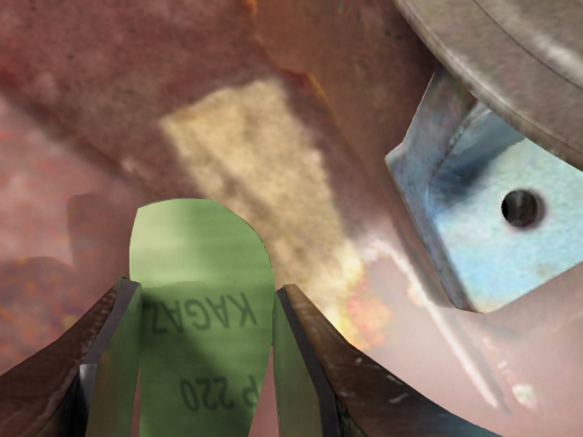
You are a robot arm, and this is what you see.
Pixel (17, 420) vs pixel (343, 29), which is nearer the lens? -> pixel (17, 420)
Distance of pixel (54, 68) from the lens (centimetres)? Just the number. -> 17.2
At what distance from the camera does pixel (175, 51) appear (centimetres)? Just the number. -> 18.0
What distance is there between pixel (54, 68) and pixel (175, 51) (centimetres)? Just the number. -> 3.3
